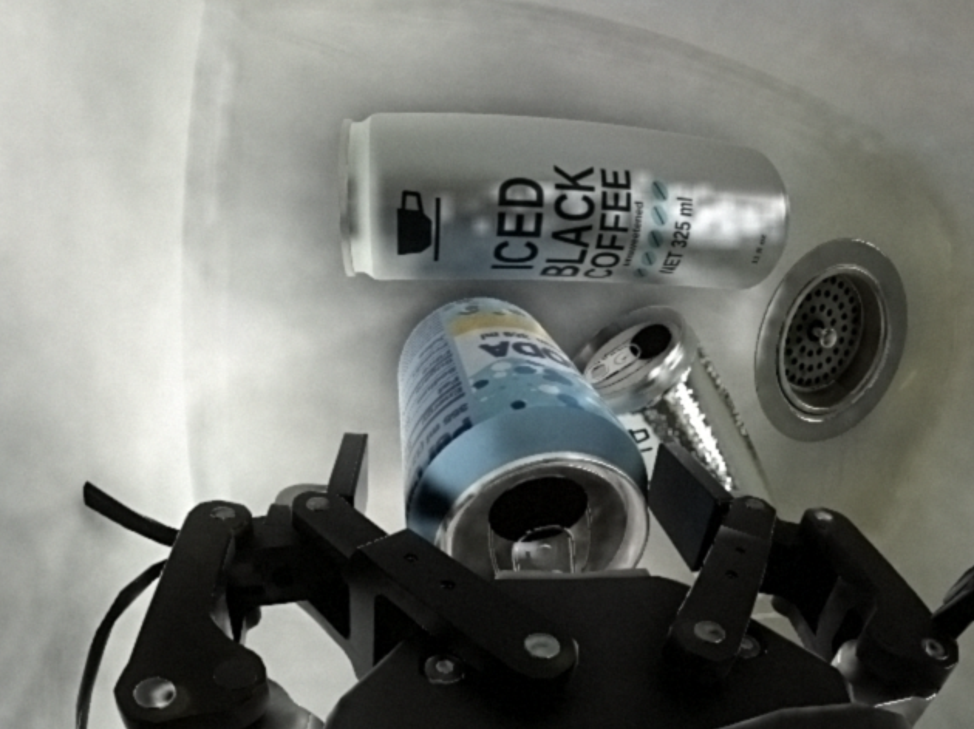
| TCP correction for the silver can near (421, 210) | 0.028 metres left / 0.072 metres up |
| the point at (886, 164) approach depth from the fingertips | 0.065 metres |
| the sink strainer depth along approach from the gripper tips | 0.106 metres |
